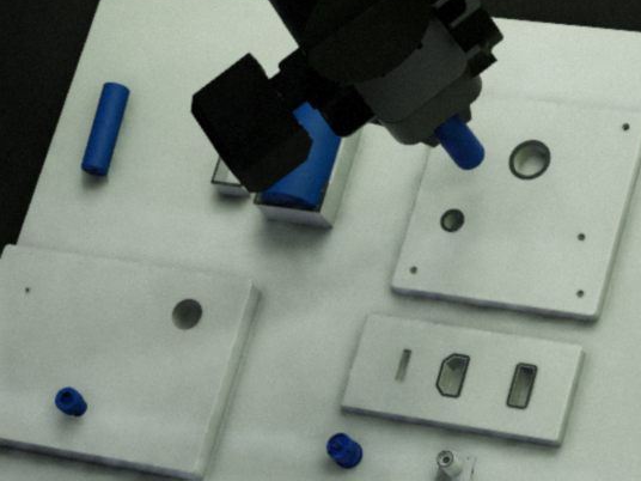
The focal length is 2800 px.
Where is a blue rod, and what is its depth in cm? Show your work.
Location: (105, 110)
Edge pixels: (93, 174), (117, 83)
Size in the image = sqrt((117 - 93)**2 + (174 - 83)**2) = 94 px
Actual size ~ 5.1 cm
Distance from the camera = focal length * actual size / size in the image = 2800 * 5.1 / 94 = 151.9 cm
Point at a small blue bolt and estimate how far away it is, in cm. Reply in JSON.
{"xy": [71, 402], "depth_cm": 141.9}
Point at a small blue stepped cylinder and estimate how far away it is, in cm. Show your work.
Location: (343, 456)
Edge pixels: (334, 460), (355, 440)
Size in the image = sqrt((355 - 334)**2 + (460 - 440)**2) = 29 px
Actual size ~ 1.4 cm
Distance from the camera = focal length * actual size / size in the image = 2800 * 1.4 / 29 = 135.2 cm
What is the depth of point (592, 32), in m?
1.437
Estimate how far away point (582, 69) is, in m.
1.429
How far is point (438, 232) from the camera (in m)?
1.409
